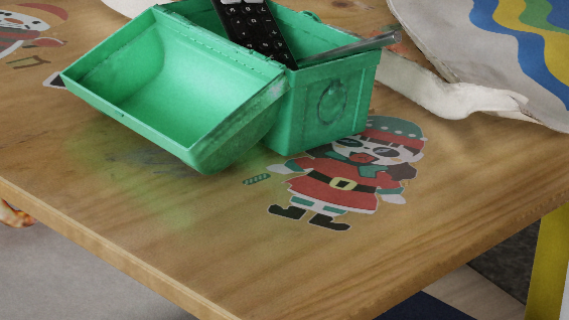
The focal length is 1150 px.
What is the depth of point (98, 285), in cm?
149.5
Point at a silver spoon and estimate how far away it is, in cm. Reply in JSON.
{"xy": [330, 54], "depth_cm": 74.1}
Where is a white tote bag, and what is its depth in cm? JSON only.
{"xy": [490, 9], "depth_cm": 98.6}
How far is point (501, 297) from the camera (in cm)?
234.6
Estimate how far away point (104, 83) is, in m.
0.742
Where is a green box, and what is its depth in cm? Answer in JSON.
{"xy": [230, 107], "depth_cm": 71.9}
